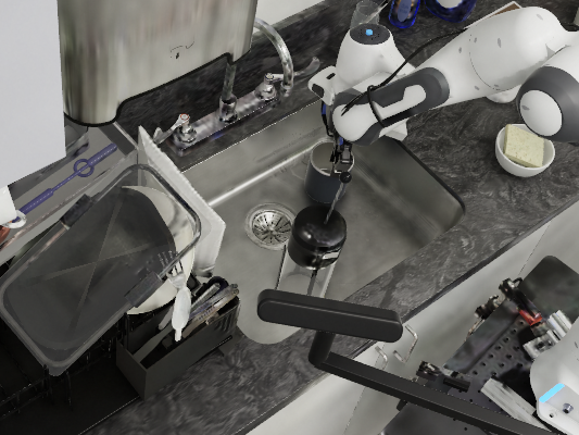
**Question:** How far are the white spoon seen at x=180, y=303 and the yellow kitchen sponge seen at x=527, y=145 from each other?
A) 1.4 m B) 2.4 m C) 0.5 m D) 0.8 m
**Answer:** D

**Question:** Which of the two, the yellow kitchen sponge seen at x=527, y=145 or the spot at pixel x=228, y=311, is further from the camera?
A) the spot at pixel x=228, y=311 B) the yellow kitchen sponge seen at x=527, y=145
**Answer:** B

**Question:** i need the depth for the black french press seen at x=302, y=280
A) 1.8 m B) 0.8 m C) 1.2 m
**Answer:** A

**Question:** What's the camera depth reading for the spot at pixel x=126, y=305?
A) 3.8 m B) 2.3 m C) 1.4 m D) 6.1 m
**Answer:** C

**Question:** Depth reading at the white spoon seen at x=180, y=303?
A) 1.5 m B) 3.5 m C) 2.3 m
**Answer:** A

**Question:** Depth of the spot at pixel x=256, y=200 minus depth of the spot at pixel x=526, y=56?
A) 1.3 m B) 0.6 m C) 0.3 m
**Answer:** B

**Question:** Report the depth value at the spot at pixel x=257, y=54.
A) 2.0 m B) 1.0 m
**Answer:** A

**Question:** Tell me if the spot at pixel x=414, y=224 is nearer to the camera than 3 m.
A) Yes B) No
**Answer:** A

